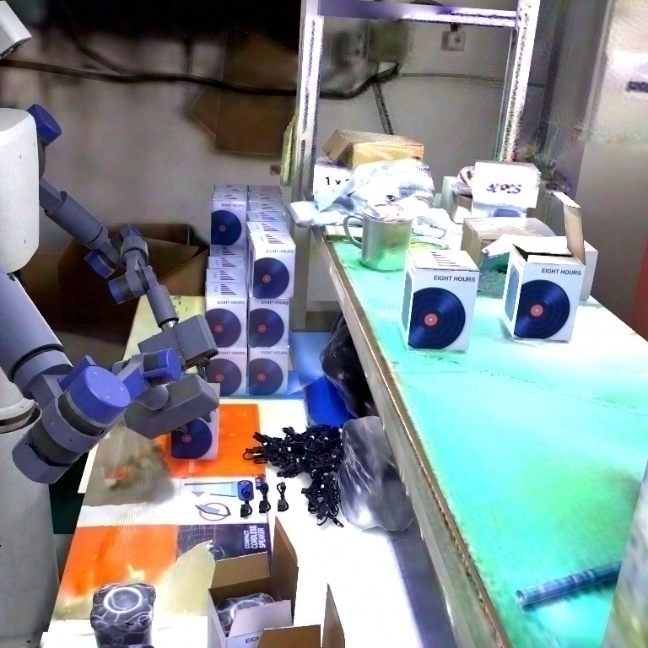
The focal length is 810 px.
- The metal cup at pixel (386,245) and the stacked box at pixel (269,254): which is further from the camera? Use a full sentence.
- Comparing how far the metal cup at pixel (386,245) and the stacked box at pixel (269,254) are from the camera, the farther is the stacked box.
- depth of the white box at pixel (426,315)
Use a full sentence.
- The camera is separated from the white box at pixel (426,315) by 115 centimeters.
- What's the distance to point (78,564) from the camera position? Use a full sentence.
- Looking through the camera, point (78,564) is about 130 centimeters away.
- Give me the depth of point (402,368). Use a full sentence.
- The camera sees point (402,368) at a depth of 111 centimeters.
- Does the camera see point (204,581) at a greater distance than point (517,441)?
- yes
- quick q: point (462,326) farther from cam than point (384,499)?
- no
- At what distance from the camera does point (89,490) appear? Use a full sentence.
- The estimated depth of point (89,490) from the camera is 149 centimeters.
